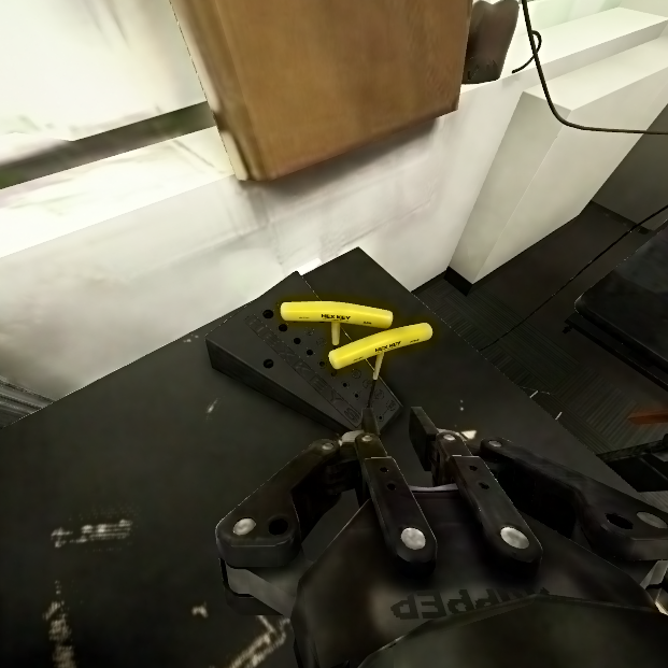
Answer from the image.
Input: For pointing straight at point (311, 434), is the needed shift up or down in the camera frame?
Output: down
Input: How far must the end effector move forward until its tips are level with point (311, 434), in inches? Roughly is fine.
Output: 3 inches
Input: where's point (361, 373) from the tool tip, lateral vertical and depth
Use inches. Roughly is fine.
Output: left by 0 inches, then up by 0 inches, then forward by 4 inches
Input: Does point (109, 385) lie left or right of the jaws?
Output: left
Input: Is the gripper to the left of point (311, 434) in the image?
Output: no
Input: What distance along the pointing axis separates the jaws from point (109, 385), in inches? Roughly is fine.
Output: 5 inches
